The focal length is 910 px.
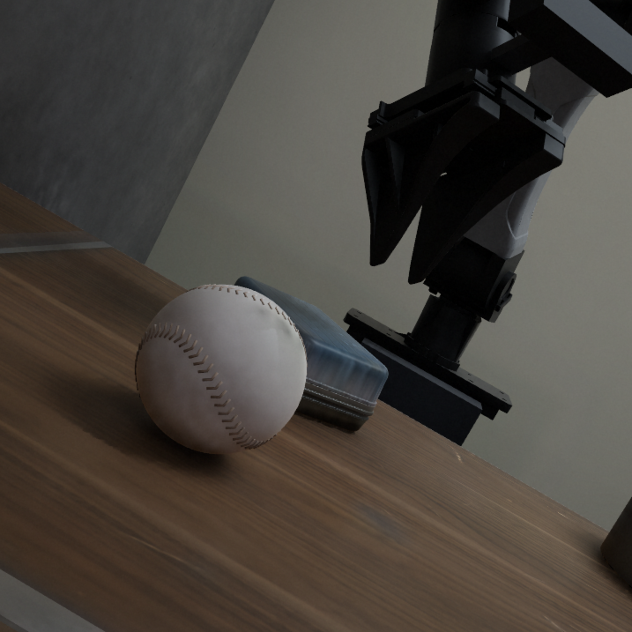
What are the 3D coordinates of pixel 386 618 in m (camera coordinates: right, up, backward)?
(0.027, -0.114, -0.345)

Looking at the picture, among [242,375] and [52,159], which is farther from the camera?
[52,159]

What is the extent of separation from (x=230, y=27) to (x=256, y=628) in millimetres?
1240

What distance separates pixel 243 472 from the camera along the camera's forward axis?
41.0 centimetres

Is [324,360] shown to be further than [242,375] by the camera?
Yes

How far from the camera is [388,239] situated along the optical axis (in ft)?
1.856

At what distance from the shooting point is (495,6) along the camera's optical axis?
1.881 feet

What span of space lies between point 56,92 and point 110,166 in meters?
0.243

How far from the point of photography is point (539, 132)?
0.546 metres

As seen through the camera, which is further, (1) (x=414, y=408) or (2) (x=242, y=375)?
(1) (x=414, y=408)

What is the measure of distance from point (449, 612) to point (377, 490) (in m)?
0.112

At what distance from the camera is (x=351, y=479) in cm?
48.1

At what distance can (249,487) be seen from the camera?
398 mm

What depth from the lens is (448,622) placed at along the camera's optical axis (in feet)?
1.217

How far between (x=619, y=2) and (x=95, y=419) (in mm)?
658

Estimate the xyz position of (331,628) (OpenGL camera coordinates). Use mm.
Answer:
(5, -107, -315)

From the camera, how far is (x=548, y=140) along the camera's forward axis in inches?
21.46
